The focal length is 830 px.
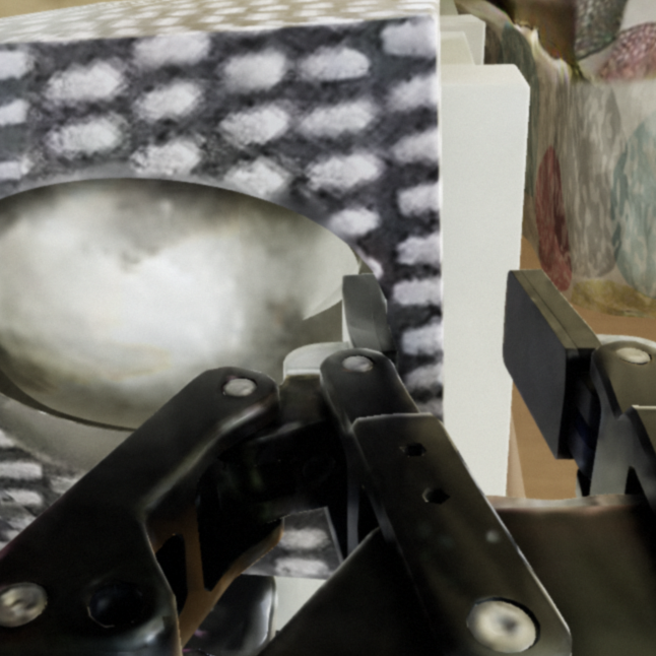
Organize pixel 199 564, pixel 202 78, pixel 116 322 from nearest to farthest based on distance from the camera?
1. pixel 199 564
2. pixel 202 78
3. pixel 116 322

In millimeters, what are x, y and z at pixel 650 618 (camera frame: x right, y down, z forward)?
(32, 29, 88)

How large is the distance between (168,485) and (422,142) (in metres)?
0.07

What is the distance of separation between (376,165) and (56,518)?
2.96 inches

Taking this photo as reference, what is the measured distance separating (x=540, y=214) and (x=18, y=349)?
482mm

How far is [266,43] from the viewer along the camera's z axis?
131mm

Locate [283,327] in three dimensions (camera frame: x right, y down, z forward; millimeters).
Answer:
(-10, 0, 178)

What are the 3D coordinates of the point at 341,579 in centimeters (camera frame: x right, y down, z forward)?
(0.1, 2.7, 9.3)

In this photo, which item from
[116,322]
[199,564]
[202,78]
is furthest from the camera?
[116,322]

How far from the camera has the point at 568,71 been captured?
486mm

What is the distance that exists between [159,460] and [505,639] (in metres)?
0.05

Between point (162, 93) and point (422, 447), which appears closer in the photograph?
point (422, 447)

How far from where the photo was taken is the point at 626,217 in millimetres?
473

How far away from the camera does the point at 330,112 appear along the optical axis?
134mm

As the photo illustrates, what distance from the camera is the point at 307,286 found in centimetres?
17.8

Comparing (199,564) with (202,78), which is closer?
(199,564)

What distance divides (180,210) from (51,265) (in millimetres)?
29

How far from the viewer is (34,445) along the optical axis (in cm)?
17.3

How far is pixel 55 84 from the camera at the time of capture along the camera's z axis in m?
0.14

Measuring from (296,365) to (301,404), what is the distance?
0.01 metres

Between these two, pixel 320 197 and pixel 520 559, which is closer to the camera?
pixel 520 559

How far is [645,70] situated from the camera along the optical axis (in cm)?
45.2

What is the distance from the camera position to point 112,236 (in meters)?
0.16
